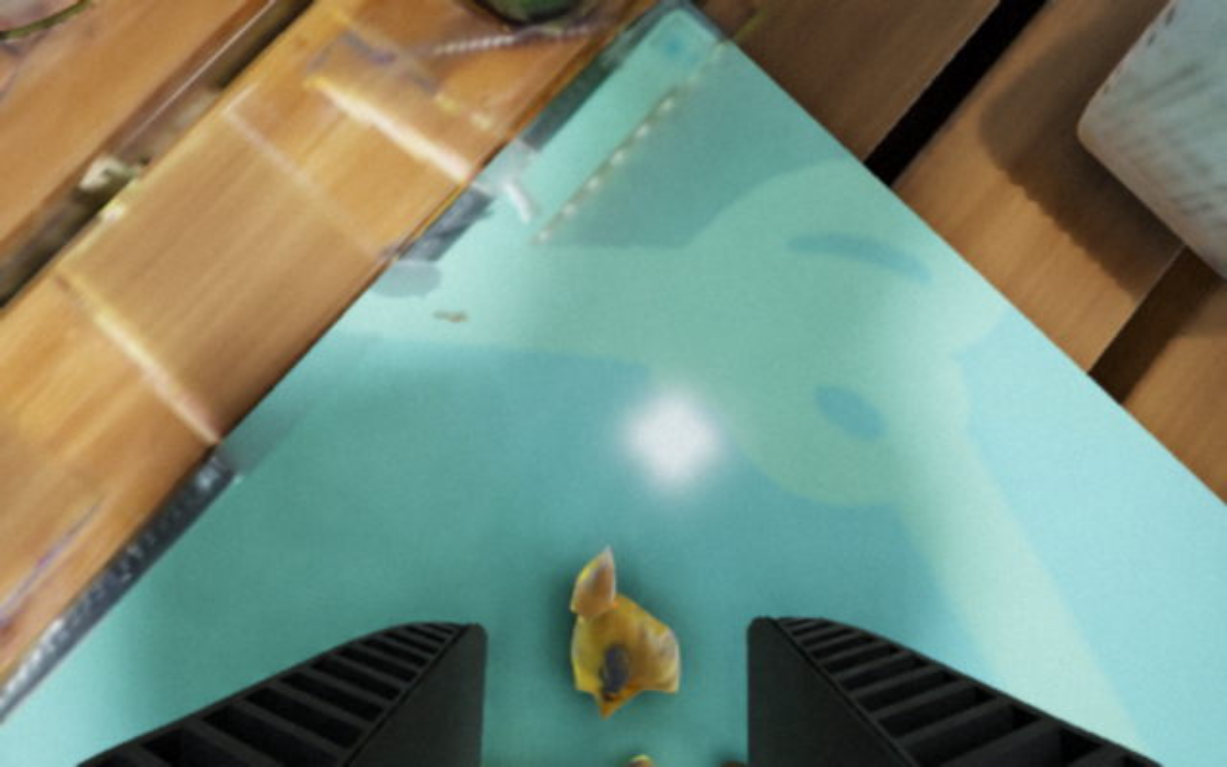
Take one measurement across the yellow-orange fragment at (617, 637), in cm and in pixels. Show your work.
Actual size ≈ 2.1 cm
Endpoints: (573, 671), (649, 614)
Size in pixels = sqrt((649 - 573)^2 + (671 - 614)^2) = 95 px
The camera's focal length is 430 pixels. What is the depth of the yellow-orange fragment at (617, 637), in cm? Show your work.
Distance = focal length * actual size / size in pixels = 430 * 2.1 / 95 = 9.5 cm
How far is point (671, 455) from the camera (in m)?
0.100
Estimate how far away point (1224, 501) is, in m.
0.103
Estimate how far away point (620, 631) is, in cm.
8.7
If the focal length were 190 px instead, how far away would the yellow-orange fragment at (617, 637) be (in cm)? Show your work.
Distance = focal length * actual size / size in pixels = 190 * 2.1 / 95 = 4.2 cm
